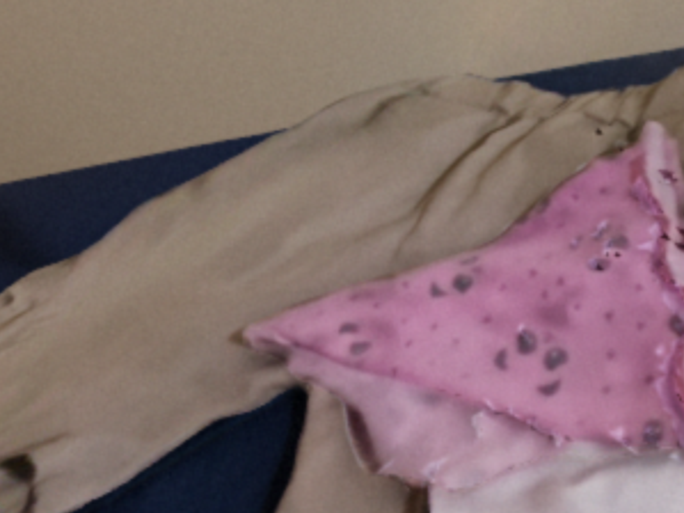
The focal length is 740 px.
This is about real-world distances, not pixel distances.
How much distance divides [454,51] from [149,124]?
36.0cm

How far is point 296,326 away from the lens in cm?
25.7

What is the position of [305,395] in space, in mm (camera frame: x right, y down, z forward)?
(-12, 47, 255)

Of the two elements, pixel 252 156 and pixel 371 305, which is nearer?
pixel 371 305

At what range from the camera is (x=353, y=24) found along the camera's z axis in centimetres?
69.3

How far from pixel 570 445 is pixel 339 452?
0.225 feet

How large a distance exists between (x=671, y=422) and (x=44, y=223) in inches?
13.10

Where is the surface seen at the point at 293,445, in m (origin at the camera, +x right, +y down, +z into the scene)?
(-0.015, 0.060, 0.239)

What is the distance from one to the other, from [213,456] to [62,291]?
4.67 inches

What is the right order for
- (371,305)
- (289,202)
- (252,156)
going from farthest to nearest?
1. (252,156)
2. (289,202)
3. (371,305)

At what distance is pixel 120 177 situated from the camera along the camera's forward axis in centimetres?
42.9

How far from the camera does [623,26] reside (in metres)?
0.615

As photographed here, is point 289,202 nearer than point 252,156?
Yes

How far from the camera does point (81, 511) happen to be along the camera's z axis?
0.240m

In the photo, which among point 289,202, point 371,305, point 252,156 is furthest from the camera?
point 252,156

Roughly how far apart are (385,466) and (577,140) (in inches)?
6.23

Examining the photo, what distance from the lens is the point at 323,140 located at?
37.8 centimetres

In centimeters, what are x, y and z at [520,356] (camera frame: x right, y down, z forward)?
(5.5, 3.1, 22.5)

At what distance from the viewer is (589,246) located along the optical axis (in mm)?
241

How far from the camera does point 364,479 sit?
21.7 centimetres

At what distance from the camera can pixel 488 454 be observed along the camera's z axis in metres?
0.198

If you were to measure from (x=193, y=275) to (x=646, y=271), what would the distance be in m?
0.177
